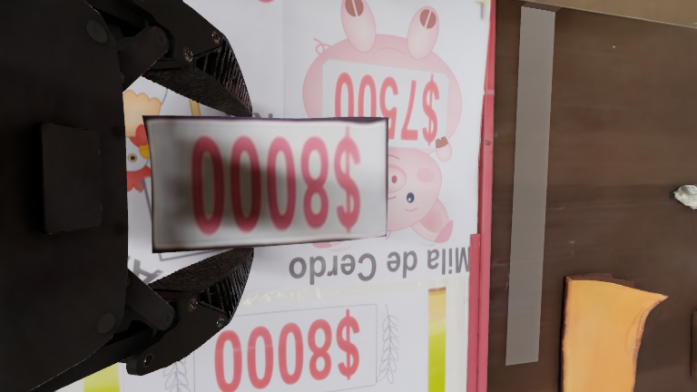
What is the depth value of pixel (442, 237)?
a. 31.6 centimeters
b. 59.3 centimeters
a.
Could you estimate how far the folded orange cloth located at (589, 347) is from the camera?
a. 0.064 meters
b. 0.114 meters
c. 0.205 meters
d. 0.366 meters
d.
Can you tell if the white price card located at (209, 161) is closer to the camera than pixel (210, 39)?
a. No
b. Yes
a.
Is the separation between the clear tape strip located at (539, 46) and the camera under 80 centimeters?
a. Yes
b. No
a.
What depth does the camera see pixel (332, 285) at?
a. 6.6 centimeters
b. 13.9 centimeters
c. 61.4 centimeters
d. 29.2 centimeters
d.
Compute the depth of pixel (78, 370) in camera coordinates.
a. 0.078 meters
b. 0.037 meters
a.
